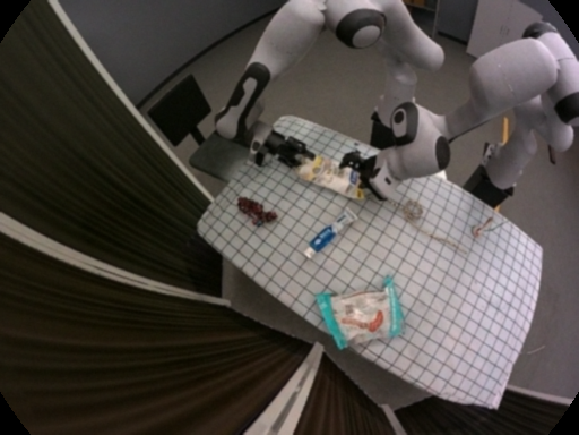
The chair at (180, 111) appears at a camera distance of 112.9 centimetres.
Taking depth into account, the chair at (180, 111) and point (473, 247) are 150.2 centimetres apart.
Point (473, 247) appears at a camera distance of 58.3 centimetres.
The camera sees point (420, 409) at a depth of 76.0 centimetres.
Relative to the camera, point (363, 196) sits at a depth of 71.7 centimetres.
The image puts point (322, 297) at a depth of 58.7 centimetres.
